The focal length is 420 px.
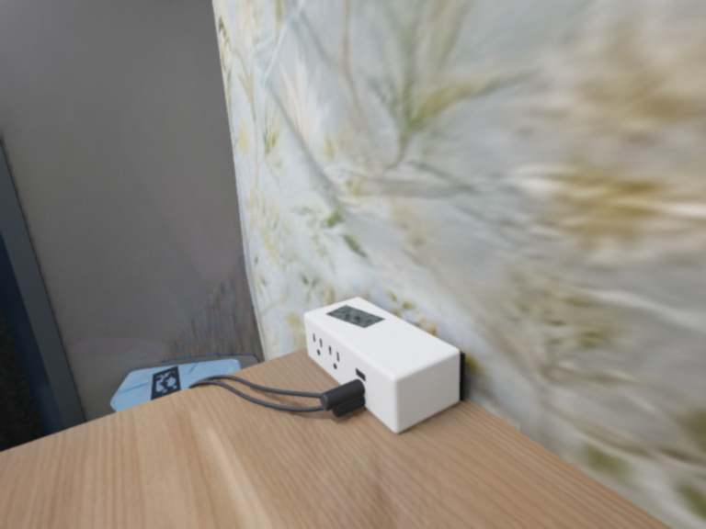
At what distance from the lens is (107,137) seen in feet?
4.288

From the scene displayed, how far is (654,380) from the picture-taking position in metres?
0.180

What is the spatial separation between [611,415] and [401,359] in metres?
0.124

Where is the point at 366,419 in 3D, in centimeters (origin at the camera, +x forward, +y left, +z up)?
(29.8, -1.0, -11.1)

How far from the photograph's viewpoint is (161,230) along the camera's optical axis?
1450mm

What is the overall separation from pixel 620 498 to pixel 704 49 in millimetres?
222

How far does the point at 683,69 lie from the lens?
112mm

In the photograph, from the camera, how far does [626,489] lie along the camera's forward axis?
0.223 metres

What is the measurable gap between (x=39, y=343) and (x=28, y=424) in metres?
0.262

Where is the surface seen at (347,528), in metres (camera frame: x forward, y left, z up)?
(0.216, 0.003, -0.137)

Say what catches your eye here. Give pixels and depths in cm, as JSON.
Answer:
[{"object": "white power strip", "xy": [400, 384], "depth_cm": 26.9}]

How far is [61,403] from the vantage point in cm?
138.5

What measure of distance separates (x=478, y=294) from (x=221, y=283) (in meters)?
1.462

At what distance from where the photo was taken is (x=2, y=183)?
3.880ft

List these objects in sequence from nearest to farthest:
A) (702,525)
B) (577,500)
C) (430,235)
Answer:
(702,525) → (577,500) → (430,235)

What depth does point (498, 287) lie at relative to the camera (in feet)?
0.805

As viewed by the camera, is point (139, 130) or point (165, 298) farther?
point (165, 298)

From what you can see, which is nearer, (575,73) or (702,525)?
(575,73)
